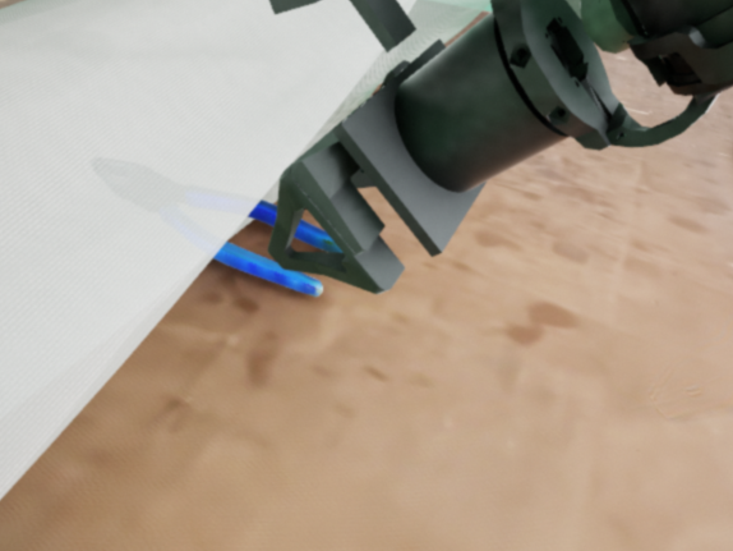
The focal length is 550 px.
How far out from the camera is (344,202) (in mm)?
229

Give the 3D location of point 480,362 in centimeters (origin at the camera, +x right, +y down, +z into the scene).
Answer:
(6.5, 5.0, 31.2)

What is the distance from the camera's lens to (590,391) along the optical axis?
0.985ft

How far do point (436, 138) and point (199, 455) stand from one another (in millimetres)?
185

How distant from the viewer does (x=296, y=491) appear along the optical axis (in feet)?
0.84

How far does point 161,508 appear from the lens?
24.9cm

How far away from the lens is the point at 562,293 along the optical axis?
13.95 inches

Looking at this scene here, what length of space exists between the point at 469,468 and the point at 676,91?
0.18 meters

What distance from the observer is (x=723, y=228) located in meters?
0.41

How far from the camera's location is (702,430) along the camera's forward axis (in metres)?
0.28

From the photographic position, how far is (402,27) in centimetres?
22.9

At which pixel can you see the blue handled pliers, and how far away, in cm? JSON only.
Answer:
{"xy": [224, 256], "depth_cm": 35.0}

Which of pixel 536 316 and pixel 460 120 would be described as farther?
pixel 536 316

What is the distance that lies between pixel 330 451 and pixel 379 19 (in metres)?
0.20

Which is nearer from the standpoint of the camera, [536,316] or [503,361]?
[503,361]

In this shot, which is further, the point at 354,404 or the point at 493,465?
the point at 354,404

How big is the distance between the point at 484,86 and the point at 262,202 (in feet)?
0.70

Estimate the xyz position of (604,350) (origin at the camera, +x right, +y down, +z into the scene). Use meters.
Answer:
(0.141, 0.045, 0.321)
